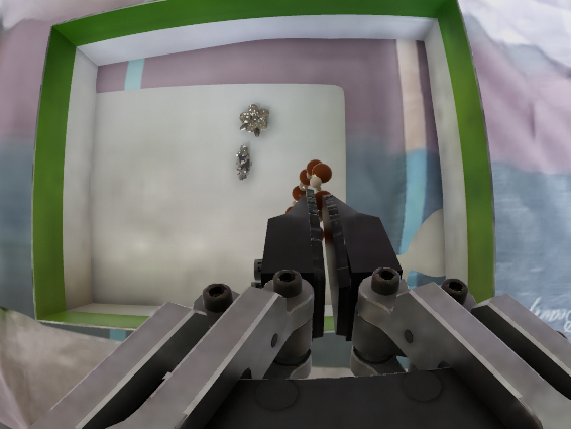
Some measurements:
Range to the silver flower charm near (258, 116)?
a: 52.9cm
b: 106.5cm
c: 26.2cm
d: 214.5cm
Answer: c
what is distance of the surface at (127, 121) to the camera
a: 56.1cm
b: 27.3cm
Answer: b
How far off is the surface at (565, 235) from whoever took this picture?
a: 6.2cm
b: 12.5cm
c: 3.1cm
d: 25.0cm
Answer: d
Depth reading at the surface at (10, 57)?
a: 27.8cm
b: 14.0cm
c: 7.1cm
d: 3.6cm
Answer: a
Estimate how far from the lens the surface at (469, 151) is.
a: 21.2cm
b: 31.0cm
Answer: a
what depth is the surface at (151, 107) at
a: 27.3cm
b: 15.2cm
c: 8.4cm
Answer: a
